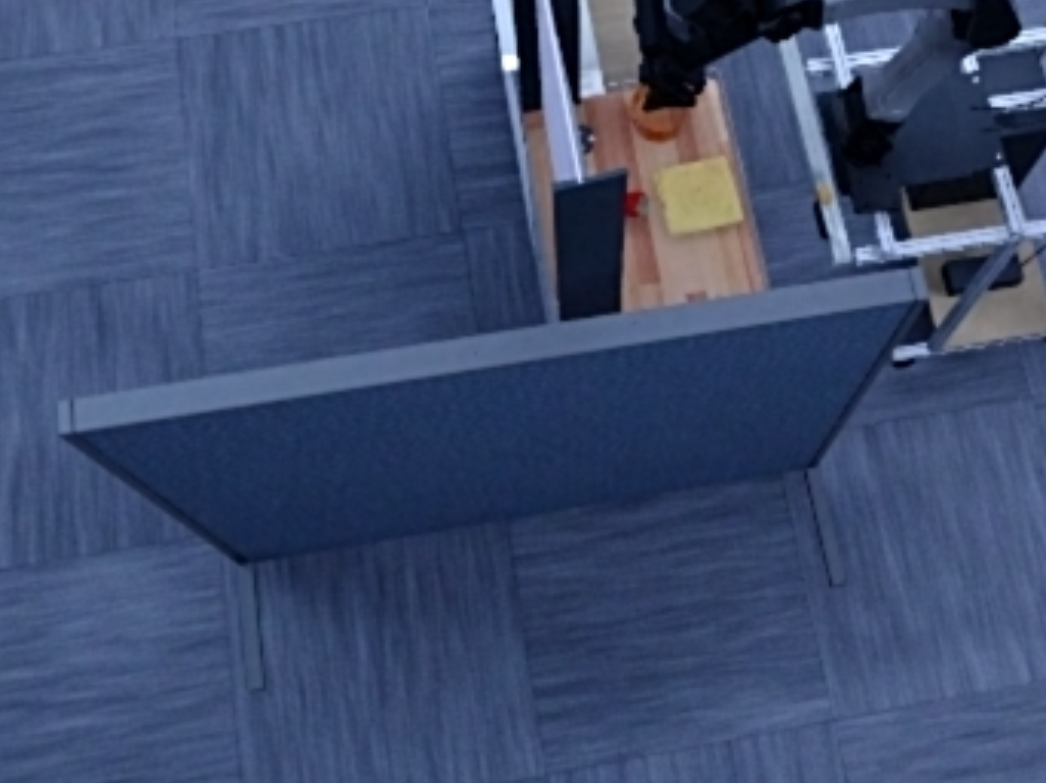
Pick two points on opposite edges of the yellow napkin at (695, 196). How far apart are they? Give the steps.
True span: about 10.9 cm
Edges: (661, 205), (733, 187)
Span in pixels = sqrt((733 - 661)^2 + (205 - 187)^2) = 74 px
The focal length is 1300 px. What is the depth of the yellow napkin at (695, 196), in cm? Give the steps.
Distance from the camera = focal length * true span / span in pixels = 1300 * 10.9 / 74 = 191.5 cm
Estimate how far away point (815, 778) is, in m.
2.21
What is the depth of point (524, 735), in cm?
221.0
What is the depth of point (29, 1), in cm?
260.3
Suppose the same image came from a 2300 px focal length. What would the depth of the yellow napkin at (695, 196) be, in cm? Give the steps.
Distance from the camera = focal length * true span / span in pixels = 2300 * 10.9 / 74 = 338.8 cm
